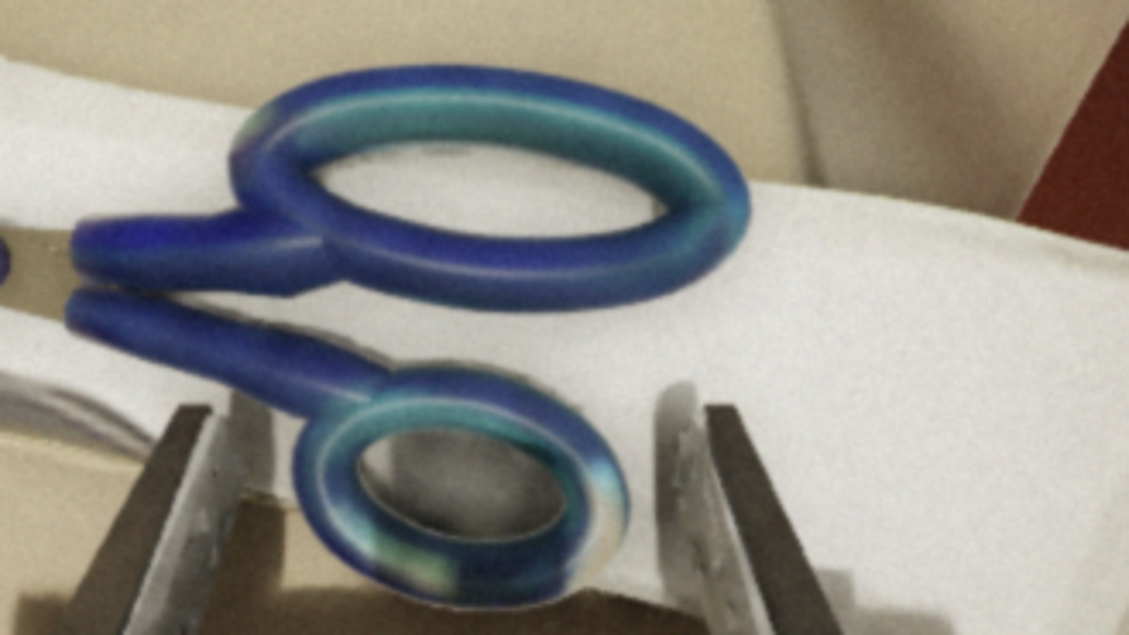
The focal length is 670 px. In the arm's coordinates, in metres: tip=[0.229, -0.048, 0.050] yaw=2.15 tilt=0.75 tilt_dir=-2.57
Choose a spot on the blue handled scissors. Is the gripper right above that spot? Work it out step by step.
Blue handled scissors: pixel (375, 108)
Going straight down, the gripper lands at: (461, 432)
Gap right in the image ~ -0.012 m
Gap up in the image ~ 0.051 m
Image right, in the arm's axes = (cos(yaw), sin(yaw)) = (cos(2.15), sin(2.15)) = (-0.547, 0.837)
Image up, in the arm's axes = (-sin(yaw), cos(yaw)) = (-0.837, -0.547)
Move = gap right * image right + gap up * image up = -0.012 * (-0.547, 0.837) + 0.051 * (-0.837, -0.547) = (-0.036, -0.038) m
Target = tip + move = (0.229, -0.048) + (-0.036, -0.038) = (0.193, -0.086) m
Length of the move = sqrt((-0.036)**2 + (-0.038)**2) = 0.052 m
Lined up (within 0.02 m)? 0.052 >= 0.02, so no
